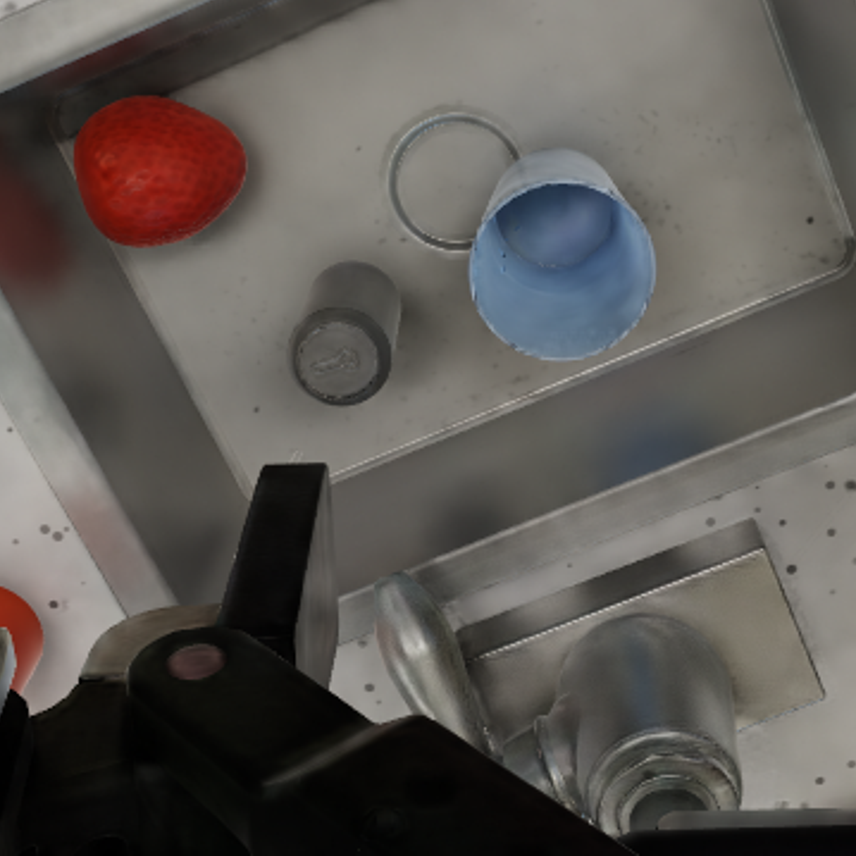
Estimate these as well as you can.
gripper opening for the dark gray cylinder at (327, 370): 28 millimetres
the blue cup at (554, 299) camera range: 405 millimetres
depth of the red rounded fruit at (139, 151): 380 millimetres
